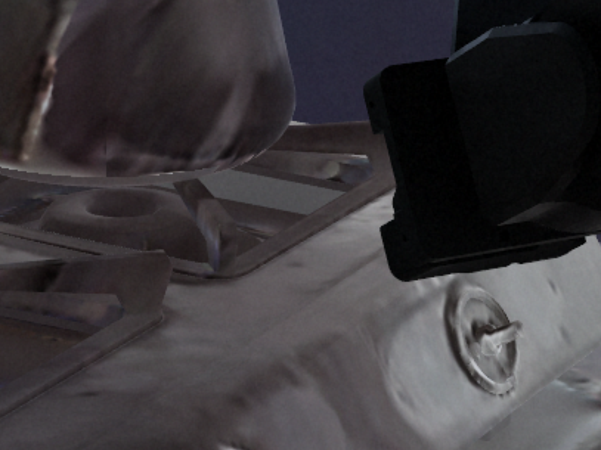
| camera depth of pixel x=457, y=357 (cm) | 132 |
| camera depth of pixel x=112, y=154 (cm) | 131 |
| camera depth of pixel x=377, y=385 (cm) | 126 |
| camera depth of pixel x=110, y=111 (cm) | 131 |
| camera depth of pixel x=263, y=96 (cm) | 135 |
| camera depth of pixel x=170, y=65 (cm) | 131 |
| pixel x=110, y=111 to pixel x=457, y=357 dist (cm) | 19 |
